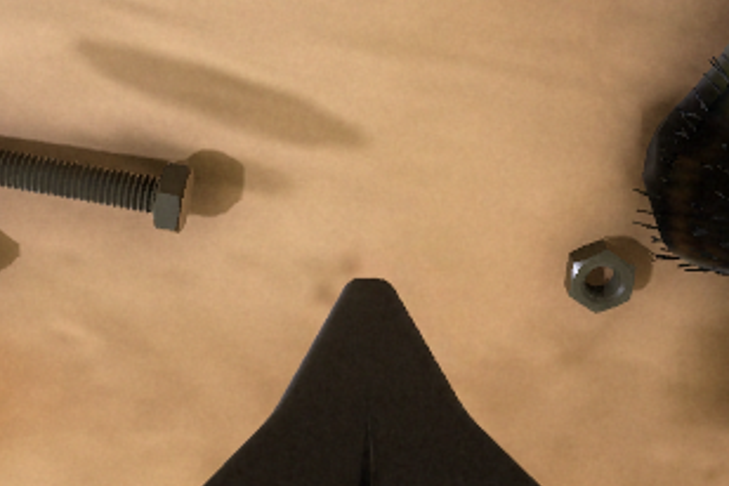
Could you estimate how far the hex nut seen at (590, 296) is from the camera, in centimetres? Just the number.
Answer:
17.2
